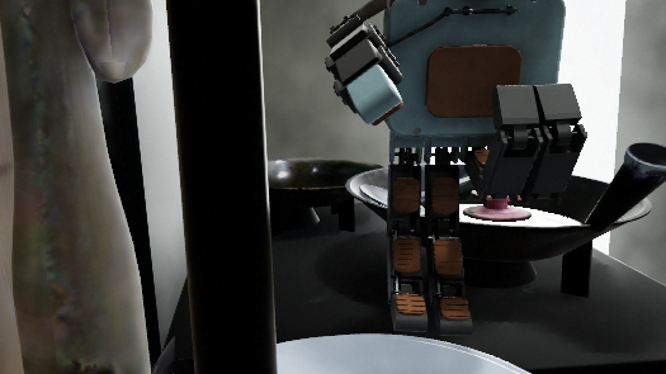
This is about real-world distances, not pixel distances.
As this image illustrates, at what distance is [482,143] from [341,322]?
0.291 meters

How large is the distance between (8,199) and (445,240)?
267mm

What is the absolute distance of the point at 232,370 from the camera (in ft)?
0.526

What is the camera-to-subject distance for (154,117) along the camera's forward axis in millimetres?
583

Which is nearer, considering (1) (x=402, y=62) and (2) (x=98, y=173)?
(2) (x=98, y=173)

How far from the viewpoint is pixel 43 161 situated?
0.176 metres

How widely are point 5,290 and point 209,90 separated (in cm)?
16.0

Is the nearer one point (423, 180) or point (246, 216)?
point (246, 216)

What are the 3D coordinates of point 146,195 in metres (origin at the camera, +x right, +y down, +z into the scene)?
(-0.172, 0.008, 0.519)

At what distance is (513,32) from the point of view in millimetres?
369

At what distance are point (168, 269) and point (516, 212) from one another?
1.329 ft

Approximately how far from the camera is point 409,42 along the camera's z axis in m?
0.369

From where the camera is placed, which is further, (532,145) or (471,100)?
(471,100)

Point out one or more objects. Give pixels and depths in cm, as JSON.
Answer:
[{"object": "black tap spout", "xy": [202, 83], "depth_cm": 14.5}]

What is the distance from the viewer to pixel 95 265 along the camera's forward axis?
18.5cm

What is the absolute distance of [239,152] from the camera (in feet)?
0.494

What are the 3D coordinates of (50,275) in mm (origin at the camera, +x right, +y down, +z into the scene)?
(-92, 29, 180)

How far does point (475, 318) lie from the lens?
2.027ft
